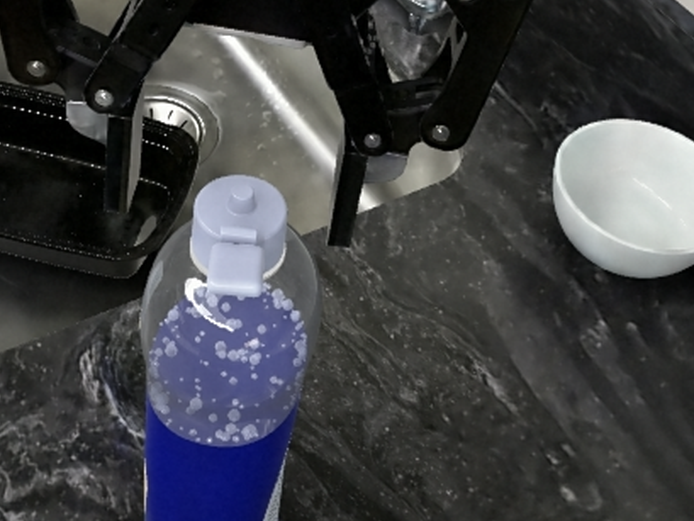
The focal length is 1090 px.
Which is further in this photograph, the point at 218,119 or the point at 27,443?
the point at 218,119

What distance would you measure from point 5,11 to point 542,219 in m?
0.496

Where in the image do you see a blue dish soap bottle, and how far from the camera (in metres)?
(248,397), 0.359 metres

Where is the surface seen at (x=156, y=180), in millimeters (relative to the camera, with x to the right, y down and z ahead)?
(-156, -66, 898)

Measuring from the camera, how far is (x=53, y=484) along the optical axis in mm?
562

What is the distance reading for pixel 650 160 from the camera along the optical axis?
73.3cm

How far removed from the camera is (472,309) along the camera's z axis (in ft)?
2.194

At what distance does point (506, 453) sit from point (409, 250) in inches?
5.94

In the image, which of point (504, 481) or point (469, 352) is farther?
point (469, 352)

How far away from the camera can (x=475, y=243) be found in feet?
2.311

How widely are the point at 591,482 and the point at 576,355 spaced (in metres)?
0.085

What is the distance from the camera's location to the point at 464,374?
2.091 feet

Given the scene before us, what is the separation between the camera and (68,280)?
0.824m

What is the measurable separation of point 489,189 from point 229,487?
39.3 cm

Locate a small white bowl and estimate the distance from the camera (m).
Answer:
(667, 194), 0.732 m

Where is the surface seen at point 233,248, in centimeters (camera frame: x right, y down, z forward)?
(-3.4, -0.4, 32.3)

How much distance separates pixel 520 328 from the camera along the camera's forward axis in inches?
26.15

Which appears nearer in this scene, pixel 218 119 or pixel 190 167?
pixel 190 167

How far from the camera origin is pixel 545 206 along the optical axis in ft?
2.409
